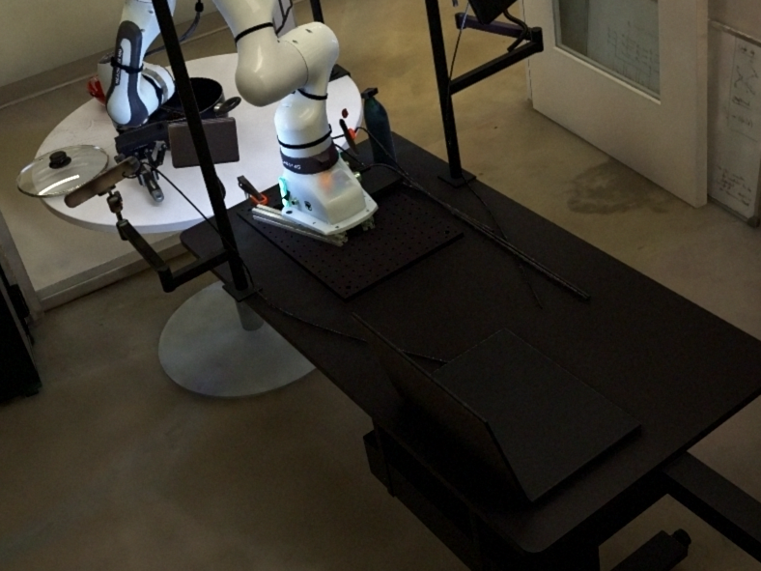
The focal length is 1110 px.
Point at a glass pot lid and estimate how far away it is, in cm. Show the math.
Location: (53, 179)
Endpoints: (20, 191), (104, 149)
Size in the image = √((104 - 20)² + (191 - 149)²) = 94 px
Physical size ≈ 24.7 cm
Depth = focal length · physical size / size in the image = 1110 · 24.7 / 94 = 291.7 cm
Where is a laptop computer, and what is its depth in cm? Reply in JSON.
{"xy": [472, 406], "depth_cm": 188.0}
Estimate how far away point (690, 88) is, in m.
3.359
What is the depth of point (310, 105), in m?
2.299
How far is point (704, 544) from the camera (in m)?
2.518
